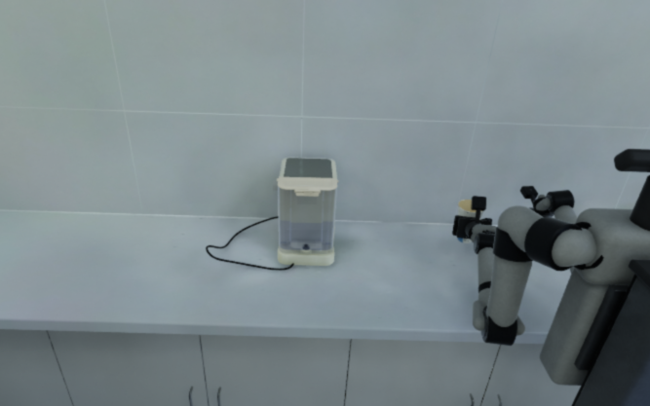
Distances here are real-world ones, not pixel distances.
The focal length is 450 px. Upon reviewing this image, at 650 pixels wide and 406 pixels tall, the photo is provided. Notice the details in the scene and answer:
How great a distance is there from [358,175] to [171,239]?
0.709 m

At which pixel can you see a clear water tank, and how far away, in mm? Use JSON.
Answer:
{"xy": [310, 202], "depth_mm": 1369}

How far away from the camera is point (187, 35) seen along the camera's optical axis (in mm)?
1410

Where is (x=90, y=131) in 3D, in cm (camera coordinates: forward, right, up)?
(155.3, -82.1, 24.9)

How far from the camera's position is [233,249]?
1.535 metres

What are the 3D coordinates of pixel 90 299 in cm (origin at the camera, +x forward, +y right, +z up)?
(128.1, -68.2, -28.0)

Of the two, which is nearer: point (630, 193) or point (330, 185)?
point (330, 185)

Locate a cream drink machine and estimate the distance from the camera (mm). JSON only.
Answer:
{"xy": [287, 168], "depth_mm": 1462}

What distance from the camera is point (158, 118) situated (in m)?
1.534

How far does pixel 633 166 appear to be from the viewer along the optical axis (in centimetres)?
80.9

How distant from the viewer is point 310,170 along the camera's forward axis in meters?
1.456

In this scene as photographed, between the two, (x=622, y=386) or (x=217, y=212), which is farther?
(x=217, y=212)

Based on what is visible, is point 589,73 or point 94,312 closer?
point 94,312

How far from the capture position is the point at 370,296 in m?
1.353

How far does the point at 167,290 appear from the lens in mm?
1331

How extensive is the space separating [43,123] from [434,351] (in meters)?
1.505

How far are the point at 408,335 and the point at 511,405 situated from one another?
540 mm

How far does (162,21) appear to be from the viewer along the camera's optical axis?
138.9 centimetres

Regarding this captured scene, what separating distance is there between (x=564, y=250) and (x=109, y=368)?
131.2 cm
